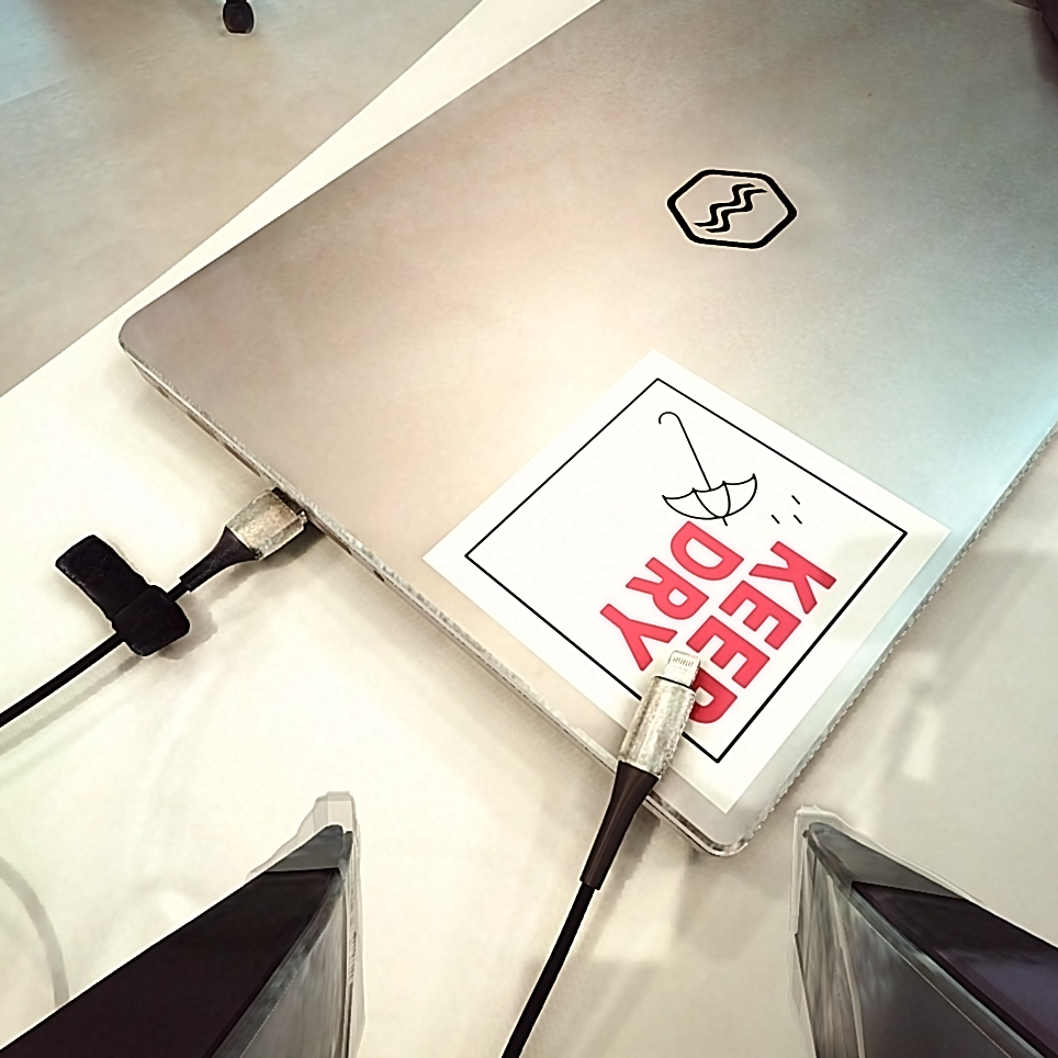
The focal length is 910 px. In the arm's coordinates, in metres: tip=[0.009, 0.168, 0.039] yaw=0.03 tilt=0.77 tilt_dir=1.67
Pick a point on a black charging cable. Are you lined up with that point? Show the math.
Black charging cable: pixel (520, 1031)
Spot straight below the gripper: (577, 1022)
Offset right in the image: about -0.011 m
Offset up in the image: about -0.002 m
Image right, in the arm's axes = (cos(yaw), sin(yaw)) = (cos(0.03), sin(0.03)) = (1.000, 0.030)
Image up, in the arm's axes = (-sin(yaw), cos(yaw)) = (-0.030, 1.000)
Move = offset right * image right + offset up * image up = -0.011 * (1.000, 0.030) + (-0.002) * (-0.030, 1.000) = (-0.011, -0.002) m
Target = tip + move = (0.009, 0.168) + (-0.011, -0.002) = (-0.002, 0.166) m
Length of the move = sqrt((-0.011)^2 + (-0.002)^2) = 0.011 m
Lined up (within 0.02 m)? 0.011 < 0.02, so yes
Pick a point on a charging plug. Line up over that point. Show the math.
Charging plug: pixel (657, 745)
Spot straight below the gripper: (577, 1022)
Offset right in the image: about 0.018 m
Offset up in the image: about 0.046 m
Image right, in the arm's axes = (cos(yaw), sin(yaw)) = (cos(0.03), sin(0.03)) = (1.000, 0.030)
Image up, in the arm's axes = (-sin(yaw), cos(yaw)) = (-0.030, 1.000)
Move = offset right * image right + offset up * image up = 0.018 * (1.000, 0.030) + 0.046 * (-0.030, 1.000) = (0.017, 0.047) m
Target = tip + move = (0.009, 0.168) + (0.017, 0.047) = (0.026, 0.215) m
Length of the move = sqrt(0.017^2 + 0.047^2) = 0.050 m
Lined up before moving (within 0.02 m)? 0.050 >= 0.02, so no
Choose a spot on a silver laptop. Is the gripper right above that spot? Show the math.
Silver laptop: pixel (767, 326)
Spot straight below the gripper: (577, 1022)
Offset right in the image: about 0.061 m
Offset up in the image: about 0.169 m
Image right, in the arm's axes = (cos(yaw), sin(yaw)) = (cos(0.03), sin(0.03)) = (1.000, 0.030)
Image up, in the arm's axes = (-sin(yaw), cos(yaw)) = (-0.030, 1.000)
Move = offset right * image right + offset up * image up = 0.061 * (1.000, 0.030) + 0.169 * (-0.030, 1.000) = (0.056, 0.171) m
Target = tip + move = (0.009, 0.168) + (0.056, 0.171) = (0.065, 0.339) m
Length of the move = sqrt(0.056^2 + 0.171^2) = 0.180 m
Lined up (within 0.02 m)? 0.180 >= 0.02, so no
